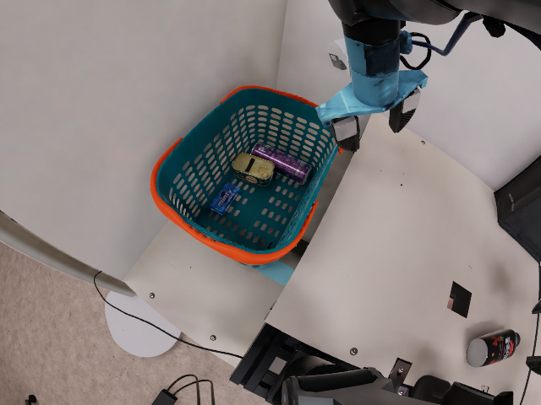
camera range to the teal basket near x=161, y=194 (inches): 13.8
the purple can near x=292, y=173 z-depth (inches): 22.7
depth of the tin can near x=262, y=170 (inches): 22.3
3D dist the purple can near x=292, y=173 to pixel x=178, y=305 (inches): 16.0
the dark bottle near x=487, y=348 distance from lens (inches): 9.3
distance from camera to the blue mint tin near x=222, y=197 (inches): 21.9
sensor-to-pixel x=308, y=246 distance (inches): 15.0
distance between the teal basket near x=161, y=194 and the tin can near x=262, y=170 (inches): 10.8
